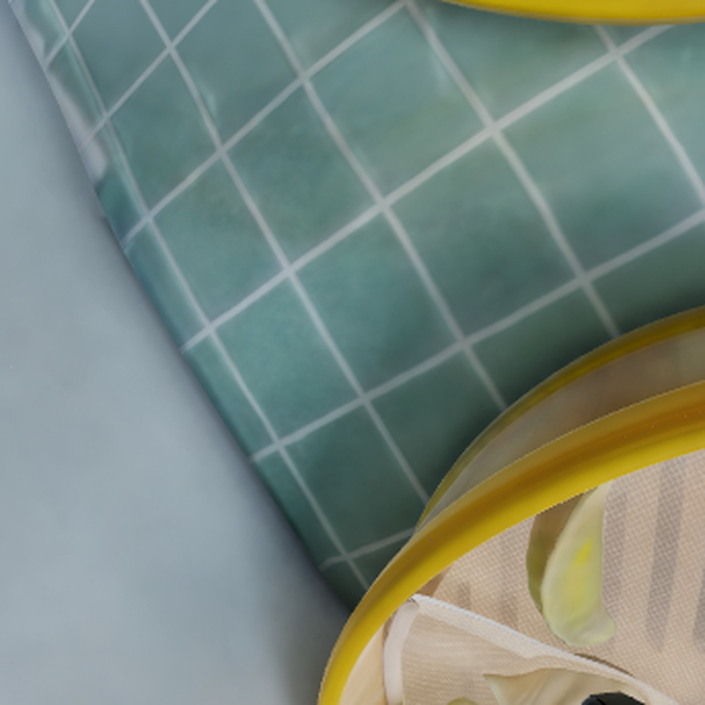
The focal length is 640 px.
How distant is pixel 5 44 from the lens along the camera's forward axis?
23.9 cm

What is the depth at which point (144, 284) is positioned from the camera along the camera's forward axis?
0.754 ft

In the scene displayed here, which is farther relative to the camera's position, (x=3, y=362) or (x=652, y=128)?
(x=3, y=362)

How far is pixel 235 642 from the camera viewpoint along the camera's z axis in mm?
194

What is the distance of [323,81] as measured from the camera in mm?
178

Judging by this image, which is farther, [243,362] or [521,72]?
[243,362]

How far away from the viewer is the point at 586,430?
4.25 inches

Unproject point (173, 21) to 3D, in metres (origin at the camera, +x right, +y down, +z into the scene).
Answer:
(-0.065, -0.116, 0.201)

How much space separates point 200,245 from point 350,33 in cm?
8.7

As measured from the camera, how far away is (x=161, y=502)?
202 millimetres

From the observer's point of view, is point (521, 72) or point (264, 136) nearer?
point (521, 72)

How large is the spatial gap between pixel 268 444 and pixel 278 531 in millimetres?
37

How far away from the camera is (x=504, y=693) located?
157mm

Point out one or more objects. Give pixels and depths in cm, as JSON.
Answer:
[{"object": "green dumpling", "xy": [551, 539], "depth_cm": 13.9}, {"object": "bamboo steamer basket", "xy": [537, 465], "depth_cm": 10.8}]

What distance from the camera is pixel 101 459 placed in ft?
0.631

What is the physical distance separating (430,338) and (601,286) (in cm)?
5.2

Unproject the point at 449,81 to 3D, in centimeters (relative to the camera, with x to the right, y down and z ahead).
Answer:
(2.5, -7.4, 16.2)

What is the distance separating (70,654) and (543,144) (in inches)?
7.35
